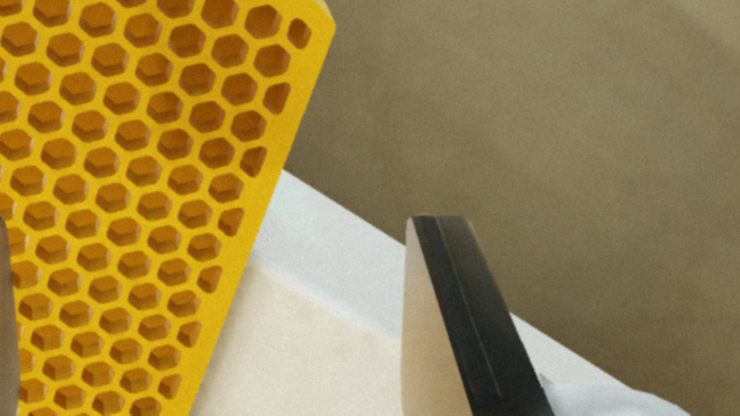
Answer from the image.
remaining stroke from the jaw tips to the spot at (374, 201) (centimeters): 26.6
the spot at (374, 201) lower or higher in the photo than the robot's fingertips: higher
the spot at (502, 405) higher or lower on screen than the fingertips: lower
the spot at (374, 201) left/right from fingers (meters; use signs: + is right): +0.044
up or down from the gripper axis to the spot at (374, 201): down
